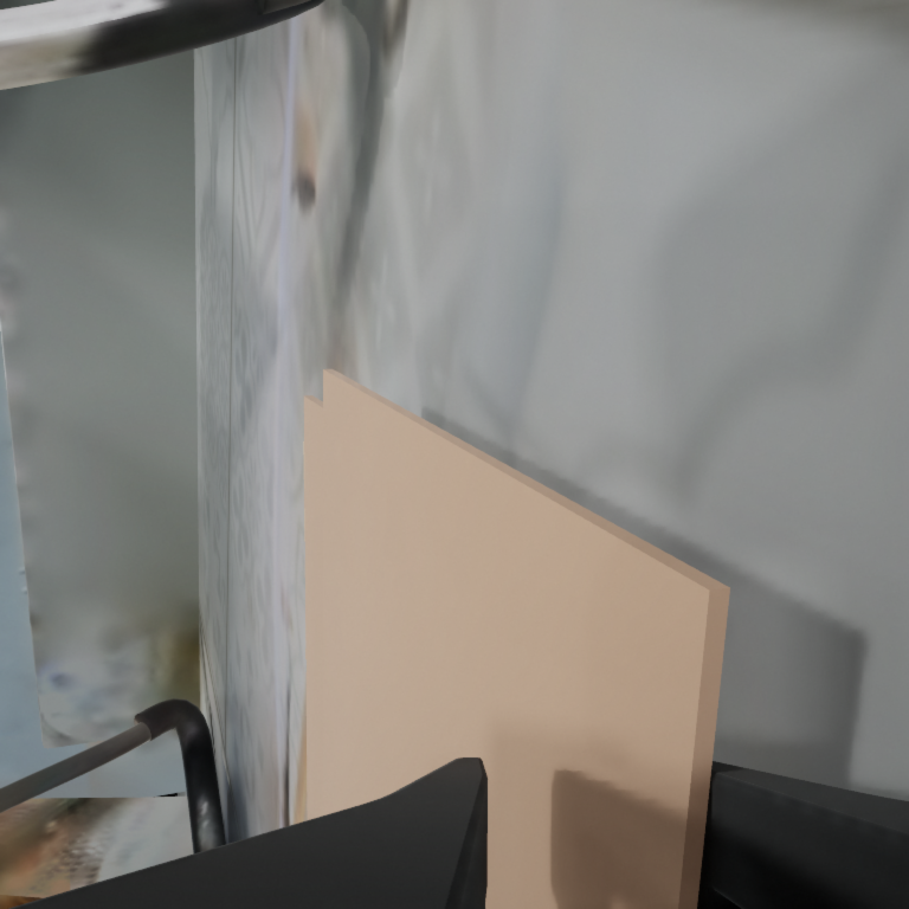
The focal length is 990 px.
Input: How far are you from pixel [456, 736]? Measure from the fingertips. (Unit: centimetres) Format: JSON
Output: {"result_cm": 3.9}
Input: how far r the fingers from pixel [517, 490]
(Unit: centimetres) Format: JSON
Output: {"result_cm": 3.6}
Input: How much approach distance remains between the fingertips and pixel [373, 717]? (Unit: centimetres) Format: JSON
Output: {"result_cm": 7.6}
